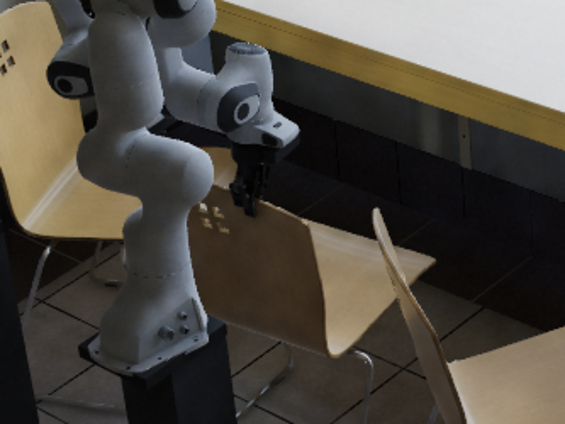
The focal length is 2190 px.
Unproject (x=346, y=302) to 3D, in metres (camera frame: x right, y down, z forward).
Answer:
(0.130, 0.184, 4.453)

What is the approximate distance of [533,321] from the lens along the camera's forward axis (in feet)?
16.724

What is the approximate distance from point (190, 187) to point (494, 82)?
112.7 cm

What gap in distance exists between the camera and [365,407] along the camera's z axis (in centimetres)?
436.2

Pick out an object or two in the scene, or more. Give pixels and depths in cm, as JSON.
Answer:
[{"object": "brown wooden chair", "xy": [260, 287], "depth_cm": 425.6}]

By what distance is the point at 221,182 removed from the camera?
4.893 m

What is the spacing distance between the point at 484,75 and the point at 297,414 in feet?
2.884

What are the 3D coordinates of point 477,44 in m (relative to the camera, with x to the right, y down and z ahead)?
(0.418, -0.358, 4.712)

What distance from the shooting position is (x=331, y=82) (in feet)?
18.206

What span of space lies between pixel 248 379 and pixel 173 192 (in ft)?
4.704

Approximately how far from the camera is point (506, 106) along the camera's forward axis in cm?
453.8

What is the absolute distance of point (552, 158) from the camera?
202.16 inches

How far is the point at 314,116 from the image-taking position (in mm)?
5650

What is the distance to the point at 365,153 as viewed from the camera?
5580mm

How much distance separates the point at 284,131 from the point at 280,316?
47.1cm

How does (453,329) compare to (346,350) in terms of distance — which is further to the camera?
(453,329)
